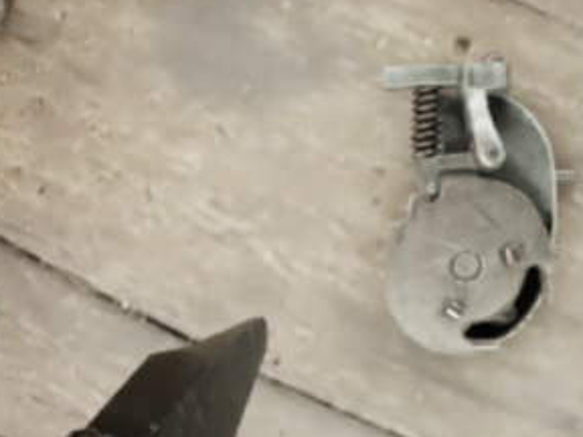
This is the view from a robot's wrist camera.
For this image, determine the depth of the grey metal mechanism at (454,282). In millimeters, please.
180 mm.
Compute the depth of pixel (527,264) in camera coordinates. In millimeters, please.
176 mm.
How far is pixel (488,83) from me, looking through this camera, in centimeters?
17 cm.
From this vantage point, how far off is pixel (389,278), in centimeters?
18 cm.
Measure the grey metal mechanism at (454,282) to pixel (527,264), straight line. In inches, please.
1 in.
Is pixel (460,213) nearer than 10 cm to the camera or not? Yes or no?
No.
